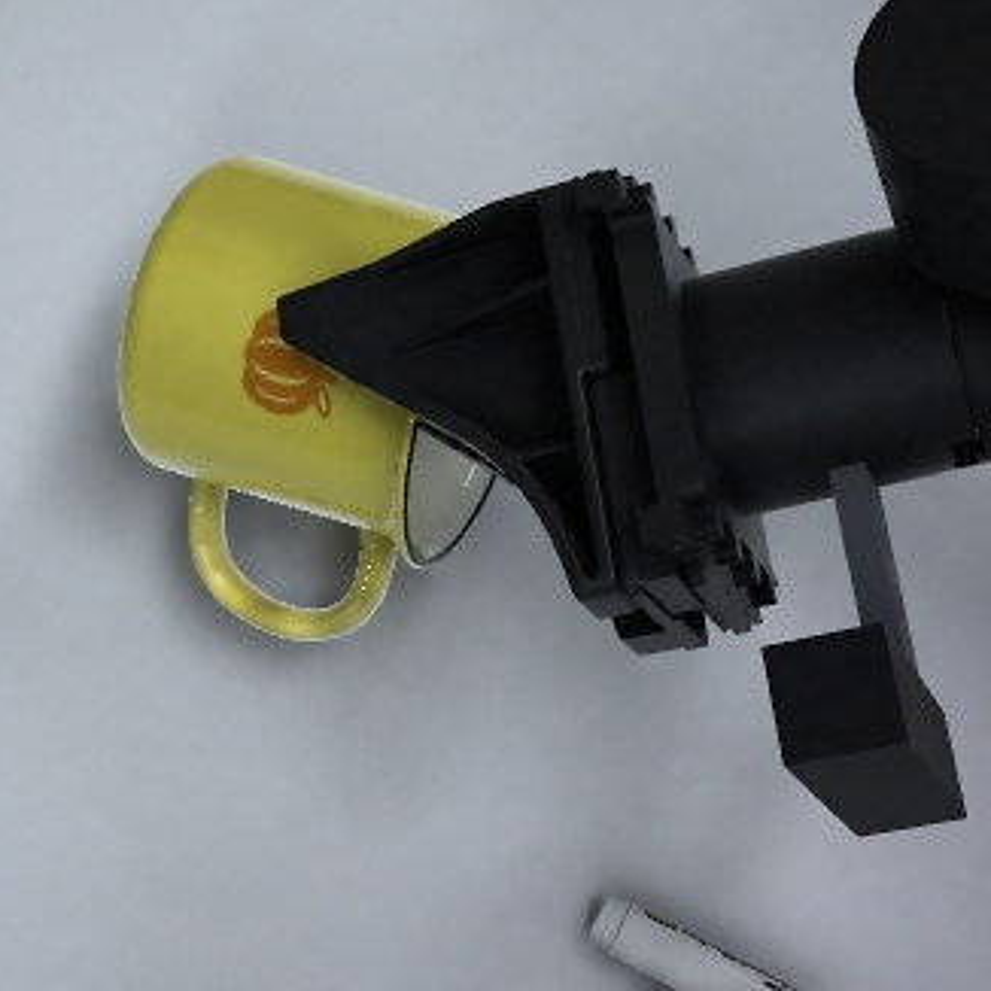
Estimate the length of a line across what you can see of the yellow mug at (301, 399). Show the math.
Actual size ≈ 12.8 cm
Edges: (270, 158), (332, 637)
Size in pixels = √((332 − 270)² + (637 − 158)²) = 483 px
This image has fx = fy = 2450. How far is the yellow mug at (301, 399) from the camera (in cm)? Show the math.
Depth = focal length × actual size / size in pixels = 2450 × 12.8 / 483 = 64.9 cm
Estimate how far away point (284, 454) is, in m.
0.62
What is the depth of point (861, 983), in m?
0.65
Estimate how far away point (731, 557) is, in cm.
54.8
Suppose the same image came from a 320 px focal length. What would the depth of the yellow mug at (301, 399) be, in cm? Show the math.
Depth = focal length × actual size / size in pixels = 320 × 12.8 / 483 = 8.5 cm
